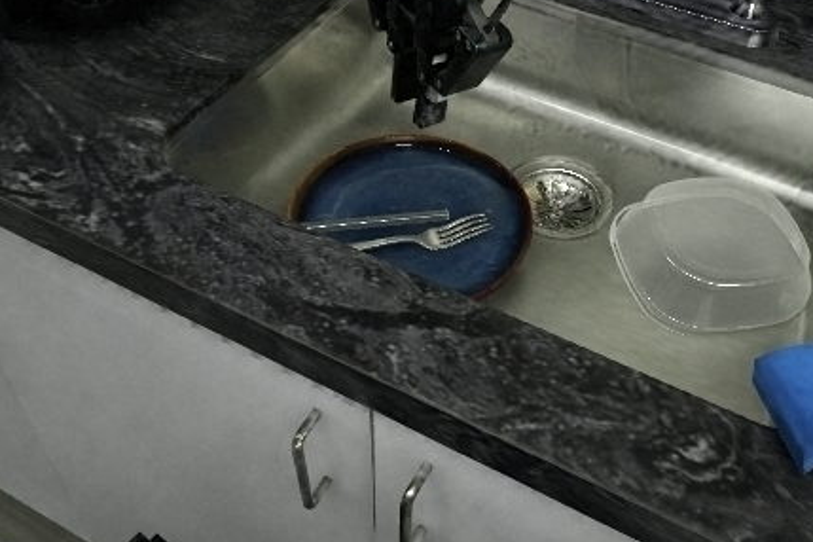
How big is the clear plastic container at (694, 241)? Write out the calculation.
True span ≈ 17.1 cm
Opposite edges: (614, 253), (809, 253)
Span in the image = 809 - 614 = 195 px
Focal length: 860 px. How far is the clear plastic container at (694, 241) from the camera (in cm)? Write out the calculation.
Distance = focal length × true span / span in the image = 860 × 17.1 / 195 = 75.4 cm
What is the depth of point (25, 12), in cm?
70.2
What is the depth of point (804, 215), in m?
0.853
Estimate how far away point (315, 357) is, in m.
0.551
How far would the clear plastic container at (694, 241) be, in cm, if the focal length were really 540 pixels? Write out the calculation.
Distance = focal length × true span / span in the image = 540 × 17.1 / 195 = 47.4 cm
